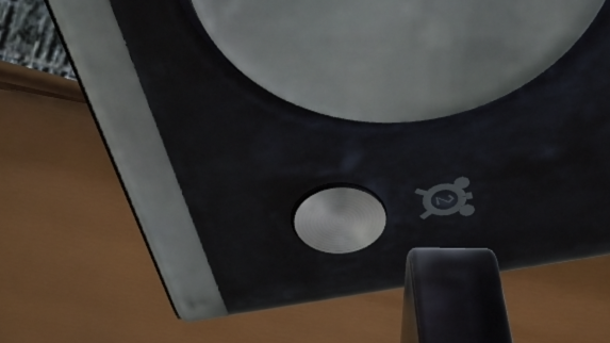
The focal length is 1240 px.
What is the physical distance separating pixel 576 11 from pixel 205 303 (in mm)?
55

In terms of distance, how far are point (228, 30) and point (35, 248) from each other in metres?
0.125

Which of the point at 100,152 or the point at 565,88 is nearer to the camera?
the point at 565,88

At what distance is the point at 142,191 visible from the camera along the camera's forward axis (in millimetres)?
131

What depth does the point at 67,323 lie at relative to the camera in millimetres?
241

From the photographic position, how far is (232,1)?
4.42 inches

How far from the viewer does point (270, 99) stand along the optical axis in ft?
0.406

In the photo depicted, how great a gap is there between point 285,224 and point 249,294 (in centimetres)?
1.2

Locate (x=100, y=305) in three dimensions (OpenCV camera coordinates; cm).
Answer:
(-3.9, 2.6, 23.8)

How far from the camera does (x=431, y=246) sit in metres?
0.137

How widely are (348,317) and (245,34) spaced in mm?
133

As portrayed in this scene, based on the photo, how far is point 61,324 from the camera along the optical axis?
0.791 feet

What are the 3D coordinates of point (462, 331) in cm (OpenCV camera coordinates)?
(1.2, 1.2, 9.2)

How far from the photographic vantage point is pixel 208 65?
0.397 feet

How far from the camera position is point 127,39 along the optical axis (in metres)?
0.119

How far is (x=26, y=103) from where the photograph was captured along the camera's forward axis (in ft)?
0.680

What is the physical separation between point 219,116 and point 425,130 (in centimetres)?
2.1

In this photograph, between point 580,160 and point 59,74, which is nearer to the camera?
point 580,160

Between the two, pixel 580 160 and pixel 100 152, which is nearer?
pixel 580 160

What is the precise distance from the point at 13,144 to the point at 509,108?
0.113 meters

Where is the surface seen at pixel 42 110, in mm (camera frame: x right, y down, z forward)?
(-44, -10, 208)
